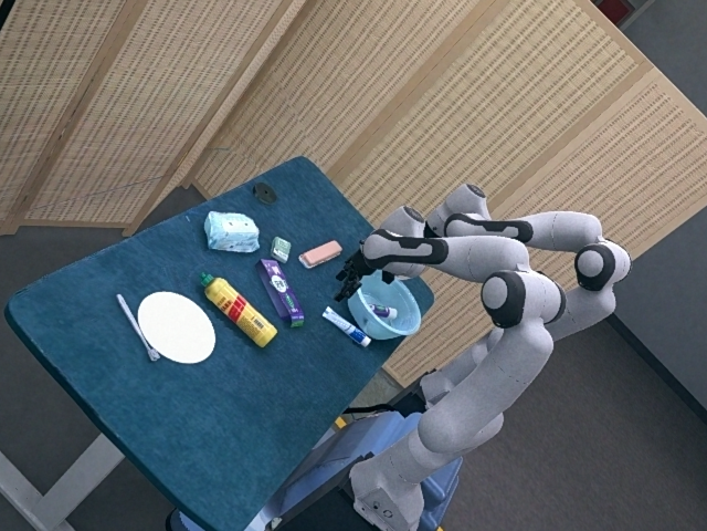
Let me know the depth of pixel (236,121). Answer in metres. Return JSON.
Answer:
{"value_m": 3.22}
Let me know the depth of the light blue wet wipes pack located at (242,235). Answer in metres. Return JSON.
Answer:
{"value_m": 2.14}
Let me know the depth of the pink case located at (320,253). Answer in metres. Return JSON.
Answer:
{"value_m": 2.39}
